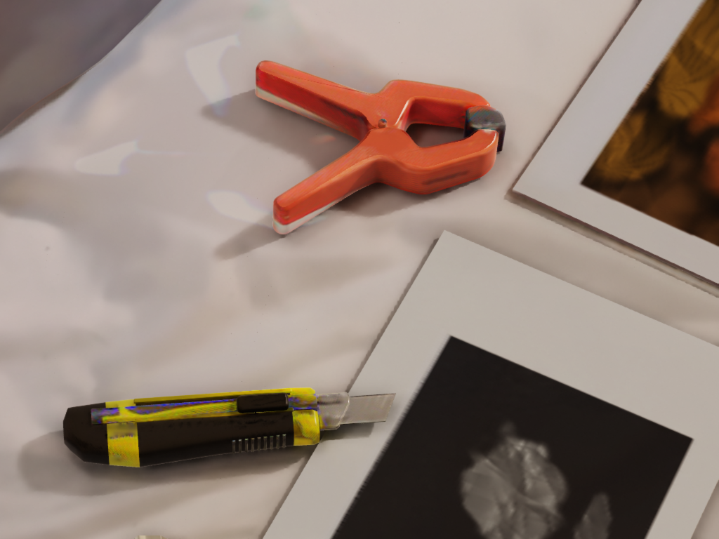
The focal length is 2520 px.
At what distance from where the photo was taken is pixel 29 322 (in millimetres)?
1411

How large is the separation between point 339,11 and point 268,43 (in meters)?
0.052

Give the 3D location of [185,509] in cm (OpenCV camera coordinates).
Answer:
(-9.3, 12.8, 134.2)

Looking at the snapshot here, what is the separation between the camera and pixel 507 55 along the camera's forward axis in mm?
1544

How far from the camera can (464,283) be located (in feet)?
4.702

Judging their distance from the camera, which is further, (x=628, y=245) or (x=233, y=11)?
(x=233, y=11)

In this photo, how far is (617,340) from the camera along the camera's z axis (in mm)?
1413

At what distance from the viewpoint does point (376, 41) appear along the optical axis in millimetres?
1548

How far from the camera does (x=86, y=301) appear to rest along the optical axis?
1421 millimetres

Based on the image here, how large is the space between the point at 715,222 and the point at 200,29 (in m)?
0.338

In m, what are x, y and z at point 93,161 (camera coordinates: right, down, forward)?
(-0.157, -0.064, 1.483)

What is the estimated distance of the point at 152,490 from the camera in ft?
4.424

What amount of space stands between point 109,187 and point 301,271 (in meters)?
0.127

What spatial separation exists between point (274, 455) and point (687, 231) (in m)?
0.284

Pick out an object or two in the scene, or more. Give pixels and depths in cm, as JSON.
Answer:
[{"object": "orange spring clamp", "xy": [349, 174], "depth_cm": 145.5}]

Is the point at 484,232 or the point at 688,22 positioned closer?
the point at 484,232

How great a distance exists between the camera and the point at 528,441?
4.496 feet

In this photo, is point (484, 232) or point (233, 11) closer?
point (484, 232)
